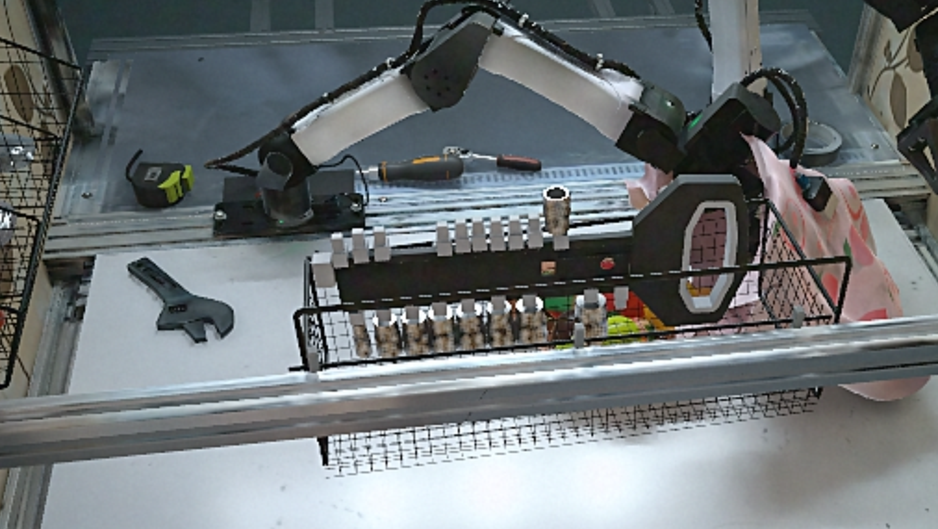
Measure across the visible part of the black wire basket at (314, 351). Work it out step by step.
True span ≈ 34.7 cm
Edge pixels: (298, 308), (848, 256)
Apparent span = √((848 − 298)² + (308 − 256)²) = 552 px
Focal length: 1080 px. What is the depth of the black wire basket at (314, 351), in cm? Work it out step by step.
Distance = focal length × true span / apparent span = 1080 × 34.7 / 552 = 67.9 cm
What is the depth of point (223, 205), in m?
1.472
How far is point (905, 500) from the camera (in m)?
1.169
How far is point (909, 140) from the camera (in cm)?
119.6
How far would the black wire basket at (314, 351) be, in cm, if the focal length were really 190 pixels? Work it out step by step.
Distance = focal length × true span / apparent span = 190 × 34.7 / 552 = 11.9 cm
